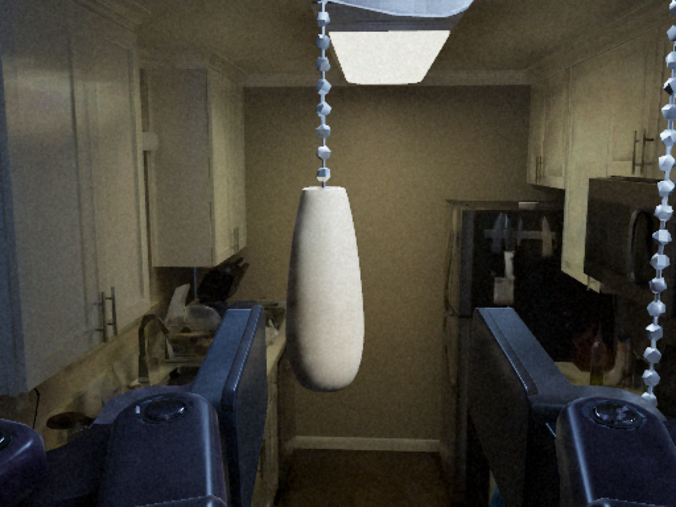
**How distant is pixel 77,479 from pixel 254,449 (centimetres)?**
3.4 centimetres.

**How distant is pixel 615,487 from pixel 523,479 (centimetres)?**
2.6 centimetres.

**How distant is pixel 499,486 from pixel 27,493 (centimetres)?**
6.6 centimetres.

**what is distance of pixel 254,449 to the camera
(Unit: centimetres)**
9.9 centimetres.

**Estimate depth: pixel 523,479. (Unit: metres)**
0.085 metres.

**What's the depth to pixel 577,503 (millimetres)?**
60 millimetres.

